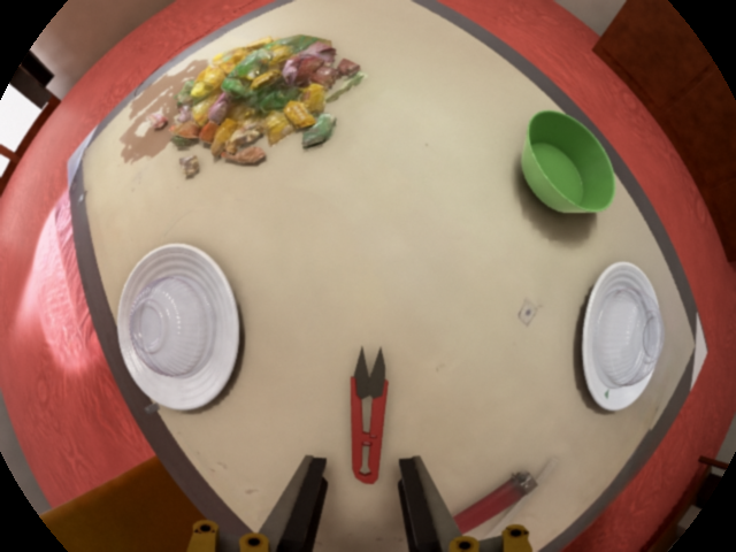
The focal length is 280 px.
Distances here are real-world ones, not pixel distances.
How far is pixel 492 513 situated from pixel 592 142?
1.067 ft

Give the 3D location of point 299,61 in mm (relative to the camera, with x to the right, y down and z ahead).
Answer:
(-66, -206, 209)

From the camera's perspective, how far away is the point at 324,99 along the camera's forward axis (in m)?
0.214

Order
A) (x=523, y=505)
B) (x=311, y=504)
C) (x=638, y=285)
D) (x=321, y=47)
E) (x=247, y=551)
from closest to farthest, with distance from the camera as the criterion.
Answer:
(x=247, y=551)
(x=311, y=504)
(x=523, y=505)
(x=638, y=285)
(x=321, y=47)

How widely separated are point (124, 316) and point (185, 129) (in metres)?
0.178

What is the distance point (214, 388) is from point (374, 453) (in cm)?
12.0

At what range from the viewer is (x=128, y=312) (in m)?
0.177

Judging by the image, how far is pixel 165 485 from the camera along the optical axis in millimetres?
258

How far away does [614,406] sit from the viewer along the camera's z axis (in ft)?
0.518

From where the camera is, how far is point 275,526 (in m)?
0.070

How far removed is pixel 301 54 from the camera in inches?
8.41

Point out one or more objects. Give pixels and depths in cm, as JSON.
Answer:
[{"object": "glue stick", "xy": [523, 501], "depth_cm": 15.4}, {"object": "green plastic bowl", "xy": [568, 159], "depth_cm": 20.3}, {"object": "red handled snips", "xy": [375, 436], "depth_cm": 16.7}, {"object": "yellow wrapped sweet", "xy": [277, 51], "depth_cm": 21.0}, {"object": "clear plastic container", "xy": [150, 323], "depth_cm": 15.2}, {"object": "white plate", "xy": [614, 399], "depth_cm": 16.2}]

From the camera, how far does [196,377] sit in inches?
6.90

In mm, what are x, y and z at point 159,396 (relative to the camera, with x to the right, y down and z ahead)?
(-164, 95, 164)

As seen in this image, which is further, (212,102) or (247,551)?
(212,102)

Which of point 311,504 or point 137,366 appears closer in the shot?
point 311,504

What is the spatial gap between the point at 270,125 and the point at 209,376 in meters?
0.206

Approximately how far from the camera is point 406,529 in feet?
0.286
